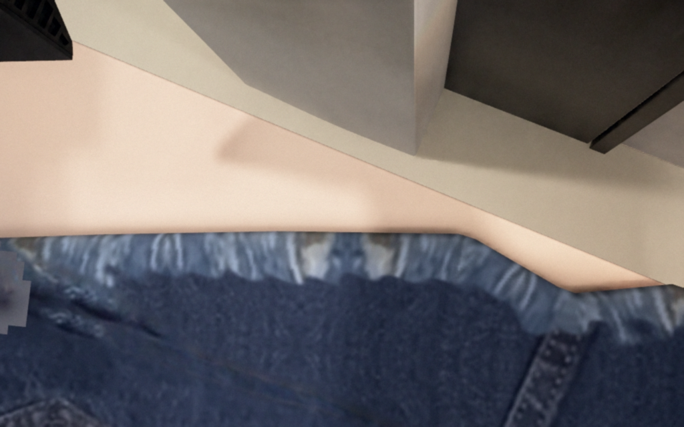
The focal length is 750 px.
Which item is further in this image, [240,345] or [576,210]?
[576,210]

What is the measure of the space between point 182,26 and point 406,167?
372mm

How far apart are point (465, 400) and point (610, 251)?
2.619 feet

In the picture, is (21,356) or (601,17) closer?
(21,356)

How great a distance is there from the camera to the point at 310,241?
237 millimetres

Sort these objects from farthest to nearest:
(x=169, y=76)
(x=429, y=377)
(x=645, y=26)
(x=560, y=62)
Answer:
(x=169, y=76), (x=560, y=62), (x=645, y=26), (x=429, y=377)

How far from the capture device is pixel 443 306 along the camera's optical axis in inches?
9.11

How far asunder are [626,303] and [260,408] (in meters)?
0.117

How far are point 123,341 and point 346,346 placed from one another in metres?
0.072

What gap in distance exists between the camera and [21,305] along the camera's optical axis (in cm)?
24.4

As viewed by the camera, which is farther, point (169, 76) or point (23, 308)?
point (169, 76)

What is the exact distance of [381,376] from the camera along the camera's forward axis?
0.231 metres

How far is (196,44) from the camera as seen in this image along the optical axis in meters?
1.042

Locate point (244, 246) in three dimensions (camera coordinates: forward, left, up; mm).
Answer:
(239, 31, -11)

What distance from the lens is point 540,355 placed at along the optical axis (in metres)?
0.227

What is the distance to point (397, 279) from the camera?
233 mm

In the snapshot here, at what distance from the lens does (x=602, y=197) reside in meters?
0.971

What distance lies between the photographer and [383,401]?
0.231 metres

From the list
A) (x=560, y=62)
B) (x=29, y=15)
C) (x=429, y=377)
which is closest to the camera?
(x=29, y=15)

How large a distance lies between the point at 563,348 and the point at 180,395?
12.0cm

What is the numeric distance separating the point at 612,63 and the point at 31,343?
583mm

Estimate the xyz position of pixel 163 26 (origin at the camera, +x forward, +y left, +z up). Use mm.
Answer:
(1048, 250, 263)

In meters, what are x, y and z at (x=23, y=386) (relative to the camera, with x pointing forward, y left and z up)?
(0.242, 0.103, -0.056)
